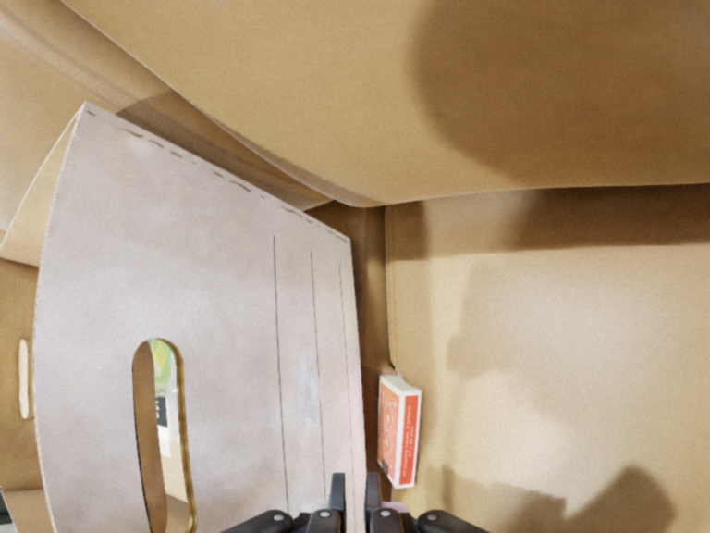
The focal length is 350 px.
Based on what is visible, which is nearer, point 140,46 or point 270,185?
point 140,46

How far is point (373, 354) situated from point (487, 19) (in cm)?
29.9

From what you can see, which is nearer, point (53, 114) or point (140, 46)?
point (140, 46)

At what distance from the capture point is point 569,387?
19.5 centimetres

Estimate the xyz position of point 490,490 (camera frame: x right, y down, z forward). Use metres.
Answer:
(0.102, 0.168, 0.214)

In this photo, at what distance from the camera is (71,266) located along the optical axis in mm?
111

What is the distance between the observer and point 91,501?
0.09 m

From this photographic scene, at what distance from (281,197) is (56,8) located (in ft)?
0.70

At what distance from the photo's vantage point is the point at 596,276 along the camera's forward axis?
0.20 m

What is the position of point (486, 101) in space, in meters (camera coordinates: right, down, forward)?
(0.056, -0.070, 0.131)

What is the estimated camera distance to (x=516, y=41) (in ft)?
0.32

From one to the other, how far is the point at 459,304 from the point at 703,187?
0.23 m

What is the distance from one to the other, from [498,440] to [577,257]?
0.14m

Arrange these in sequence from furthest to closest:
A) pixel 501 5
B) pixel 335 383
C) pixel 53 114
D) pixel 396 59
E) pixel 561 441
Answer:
pixel 335 383, pixel 561 441, pixel 53 114, pixel 396 59, pixel 501 5

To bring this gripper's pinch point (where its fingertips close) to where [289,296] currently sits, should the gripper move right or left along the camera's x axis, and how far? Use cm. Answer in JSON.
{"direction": "left", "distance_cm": 4.5}

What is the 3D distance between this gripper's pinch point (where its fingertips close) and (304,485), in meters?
0.07

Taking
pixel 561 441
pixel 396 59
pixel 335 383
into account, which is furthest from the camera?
pixel 335 383

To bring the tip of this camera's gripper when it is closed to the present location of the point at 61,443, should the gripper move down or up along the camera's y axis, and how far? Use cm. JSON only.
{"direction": "up", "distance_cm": 4.9}

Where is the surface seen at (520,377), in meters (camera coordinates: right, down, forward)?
(0.116, 0.077, 0.219)

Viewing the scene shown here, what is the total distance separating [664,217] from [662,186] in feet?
0.10

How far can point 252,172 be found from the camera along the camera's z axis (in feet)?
0.76

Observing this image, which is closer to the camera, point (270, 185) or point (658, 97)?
point (658, 97)

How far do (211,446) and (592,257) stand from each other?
266mm

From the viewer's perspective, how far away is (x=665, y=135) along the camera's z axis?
10.9 centimetres

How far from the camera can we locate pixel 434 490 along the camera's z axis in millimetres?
250

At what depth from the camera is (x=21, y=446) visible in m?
0.26

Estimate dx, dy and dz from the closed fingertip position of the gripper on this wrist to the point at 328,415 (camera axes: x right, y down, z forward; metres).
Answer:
(-0.020, -0.005, 0.087)
